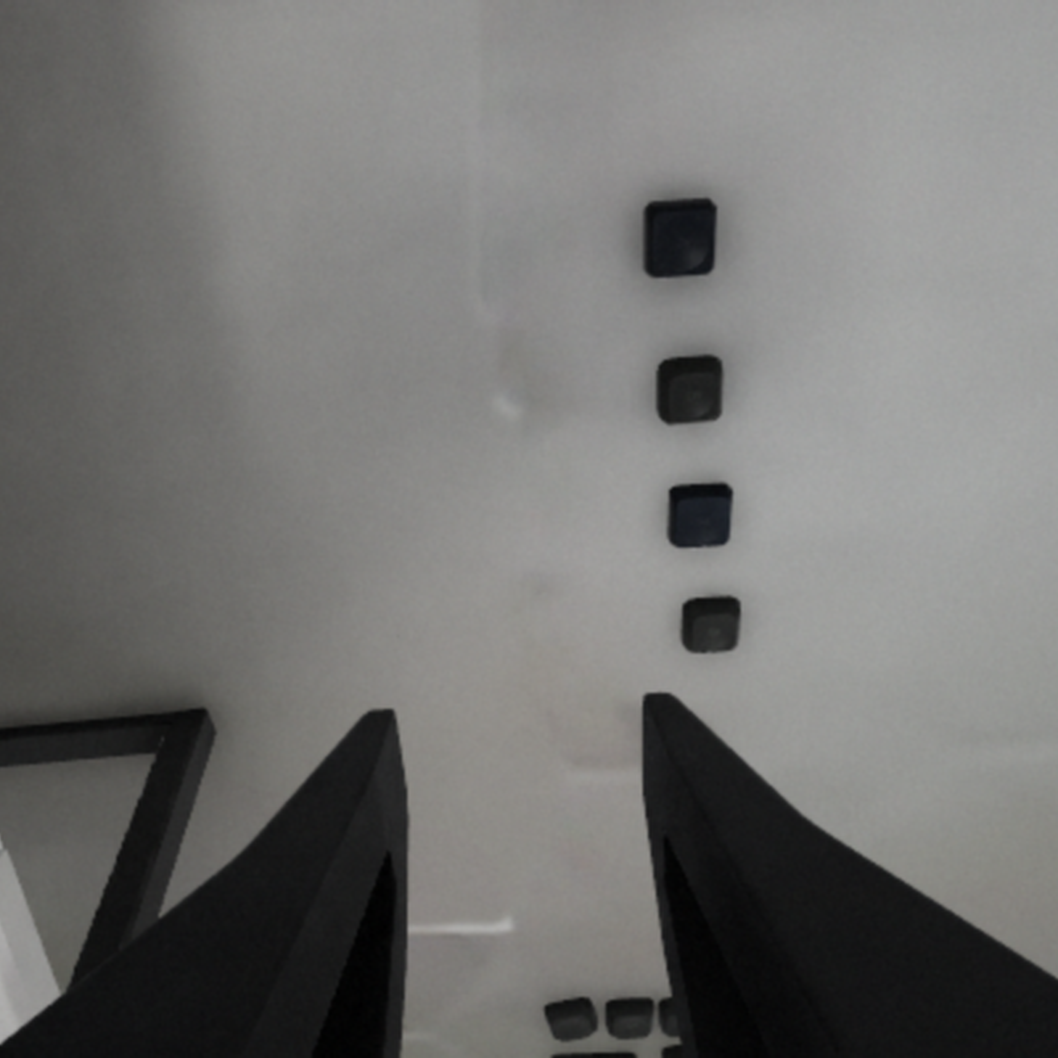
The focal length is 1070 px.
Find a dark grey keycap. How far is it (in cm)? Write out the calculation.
Location: (704, 379)
Edge pixels: (656, 390), (721, 390)
Size in pixels = 721 − 656 = 65 px
Real size ≈ 1.7 cm
Depth = focal length × real size / size in pixels = 1070 × 1.7 / 65 = 28.0 cm
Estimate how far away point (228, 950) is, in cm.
6.6
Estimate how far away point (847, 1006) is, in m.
0.06
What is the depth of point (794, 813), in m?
0.08
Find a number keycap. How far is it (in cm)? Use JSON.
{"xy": [686, 517], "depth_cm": 30.2}
